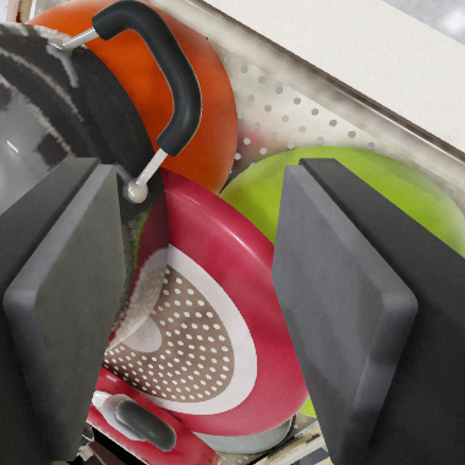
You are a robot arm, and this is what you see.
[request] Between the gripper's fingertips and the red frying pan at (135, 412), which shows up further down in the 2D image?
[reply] the red frying pan at (135, 412)
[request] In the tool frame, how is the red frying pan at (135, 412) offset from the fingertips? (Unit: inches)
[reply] left 0.9 inches, down 3.9 inches, forward 0.9 inches
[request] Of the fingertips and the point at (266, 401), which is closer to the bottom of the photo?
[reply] the point at (266, 401)
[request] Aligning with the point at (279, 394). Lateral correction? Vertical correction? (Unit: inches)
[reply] right 2.3 inches, down 7.1 inches
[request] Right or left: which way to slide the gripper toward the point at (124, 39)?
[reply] left
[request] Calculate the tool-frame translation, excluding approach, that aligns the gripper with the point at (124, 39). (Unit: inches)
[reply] left 1.8 inches, up 1.3 inches
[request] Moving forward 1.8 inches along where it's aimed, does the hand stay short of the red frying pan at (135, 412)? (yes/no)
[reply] no
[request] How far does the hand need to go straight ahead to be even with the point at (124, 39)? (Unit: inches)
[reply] 6.8 inches
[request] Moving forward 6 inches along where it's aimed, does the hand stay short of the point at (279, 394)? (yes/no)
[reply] no
